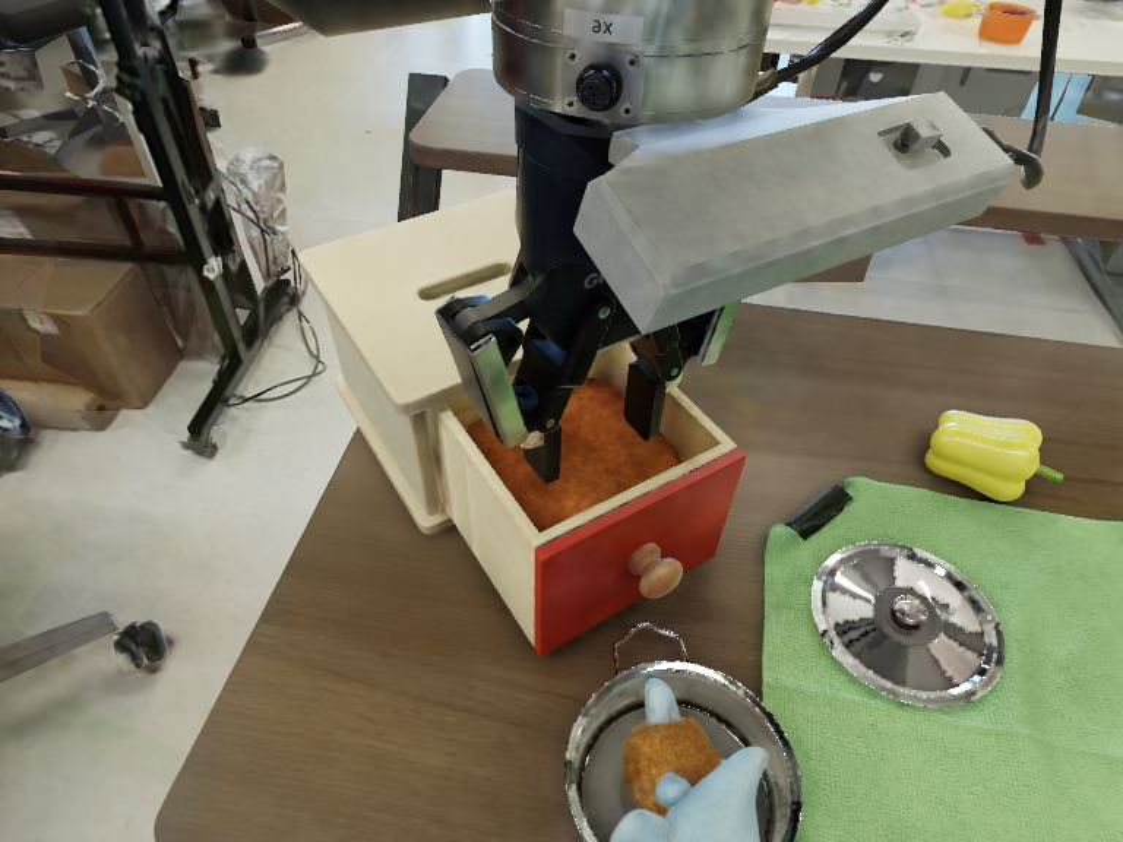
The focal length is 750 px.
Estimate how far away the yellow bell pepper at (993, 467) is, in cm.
45.6
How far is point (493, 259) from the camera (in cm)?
43.9
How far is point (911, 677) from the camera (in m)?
0.38
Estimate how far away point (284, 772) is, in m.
0.34
